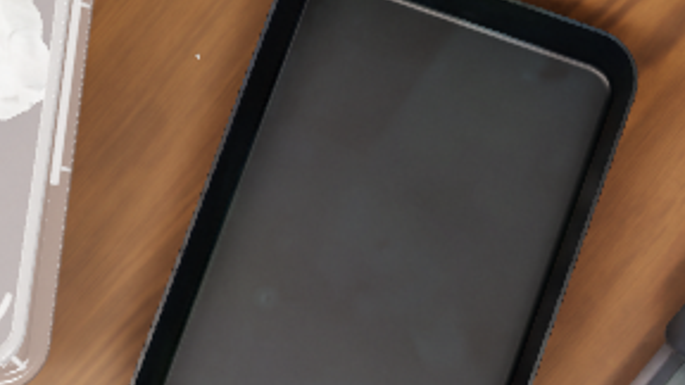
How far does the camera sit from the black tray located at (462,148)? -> The camera is 1.55 meters from the black tray located at (462,148).
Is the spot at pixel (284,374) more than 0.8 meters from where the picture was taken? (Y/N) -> Y.
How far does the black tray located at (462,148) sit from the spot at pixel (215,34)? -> Best guess: 0.14 meters.
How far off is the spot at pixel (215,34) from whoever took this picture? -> The camera is 1.57 meters from the spot at pixel (215,34).
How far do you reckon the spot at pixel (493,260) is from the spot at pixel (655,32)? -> Around 0.15 meters, point to point.
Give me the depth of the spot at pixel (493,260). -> I'd estimate 1.55 meters.
